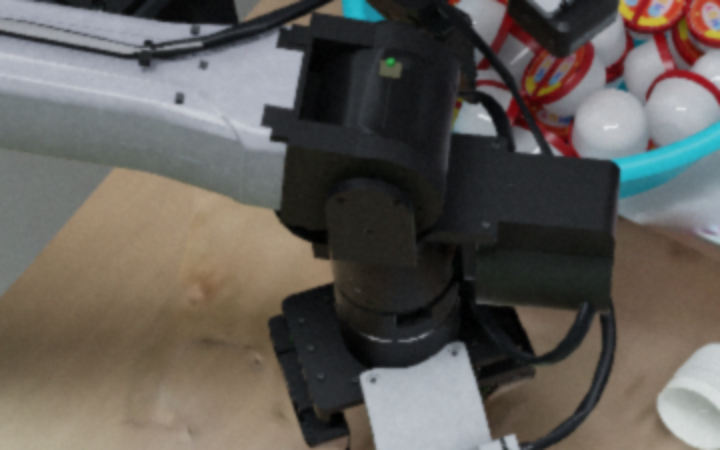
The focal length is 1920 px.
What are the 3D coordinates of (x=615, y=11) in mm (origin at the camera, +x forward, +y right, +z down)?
(910, 121, -102)

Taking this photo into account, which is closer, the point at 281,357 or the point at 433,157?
the point at 433,157

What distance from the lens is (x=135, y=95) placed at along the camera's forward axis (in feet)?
2.461

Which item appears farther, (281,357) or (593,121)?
(593,121)

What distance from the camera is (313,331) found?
0.915 meters

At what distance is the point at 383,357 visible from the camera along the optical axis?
885 millimetres

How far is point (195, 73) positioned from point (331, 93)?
55 millimetres

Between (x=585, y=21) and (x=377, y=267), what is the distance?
0.169 meters

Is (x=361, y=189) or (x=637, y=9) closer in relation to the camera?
(x=361, y=189)

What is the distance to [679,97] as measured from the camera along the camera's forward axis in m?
1.107

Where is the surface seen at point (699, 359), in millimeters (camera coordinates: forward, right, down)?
(1048, 186, 73)

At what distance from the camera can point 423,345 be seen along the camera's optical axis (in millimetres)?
879

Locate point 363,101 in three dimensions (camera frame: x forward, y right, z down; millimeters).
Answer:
(756, 1, -49)

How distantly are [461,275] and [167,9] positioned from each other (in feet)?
1.843

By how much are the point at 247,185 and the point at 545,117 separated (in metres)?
0.417

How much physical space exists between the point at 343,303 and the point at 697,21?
37.9cm

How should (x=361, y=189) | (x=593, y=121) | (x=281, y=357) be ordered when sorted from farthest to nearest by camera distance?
(x=593, y=121)
(x=281, y=357)
(x=361, y=189)

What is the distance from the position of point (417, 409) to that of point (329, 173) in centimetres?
16.8

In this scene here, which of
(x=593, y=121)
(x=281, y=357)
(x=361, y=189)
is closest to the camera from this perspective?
(x=361, y=189)

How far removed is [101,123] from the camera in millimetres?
759

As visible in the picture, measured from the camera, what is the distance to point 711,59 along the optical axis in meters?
1.130

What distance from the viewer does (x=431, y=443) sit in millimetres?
875

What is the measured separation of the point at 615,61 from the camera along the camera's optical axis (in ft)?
3.795
